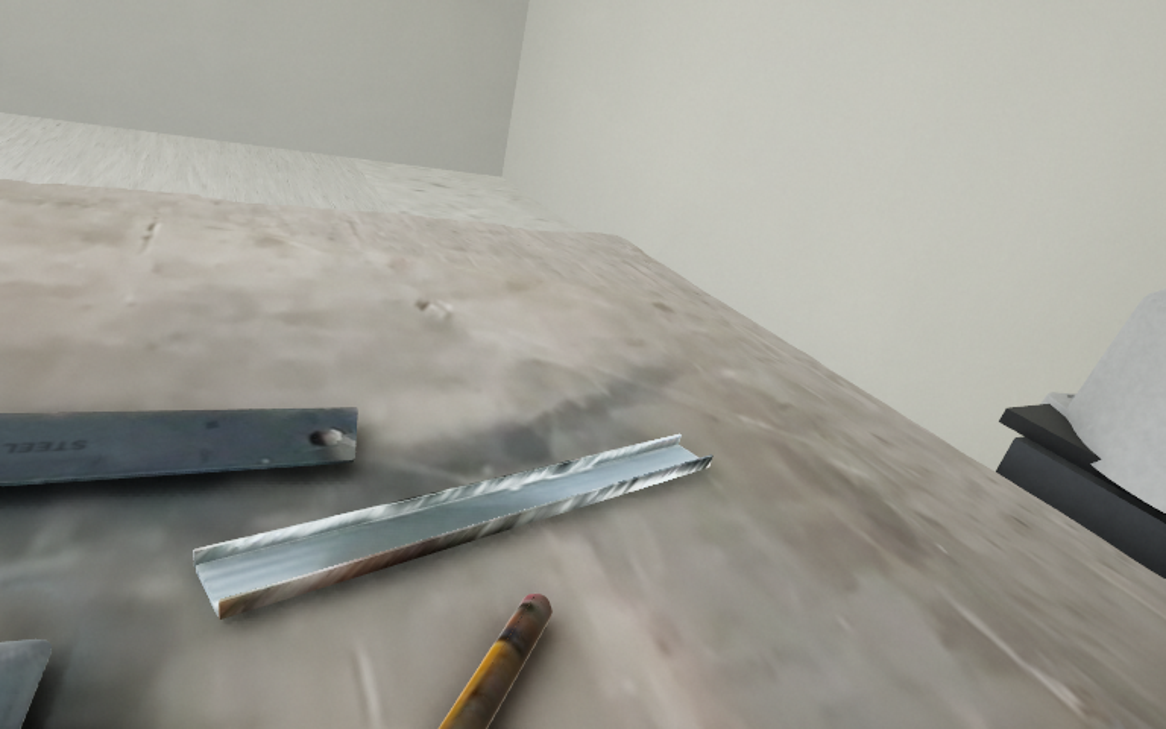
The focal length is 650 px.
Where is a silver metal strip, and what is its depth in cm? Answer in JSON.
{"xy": [293, 573], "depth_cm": 16.0}
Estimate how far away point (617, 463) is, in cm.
23.6
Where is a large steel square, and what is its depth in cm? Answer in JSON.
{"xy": [73, 454], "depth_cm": 17.5}
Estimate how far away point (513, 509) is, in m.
0.201
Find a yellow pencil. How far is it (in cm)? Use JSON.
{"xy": [486, 685], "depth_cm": 13.7}
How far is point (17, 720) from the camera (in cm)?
11.2
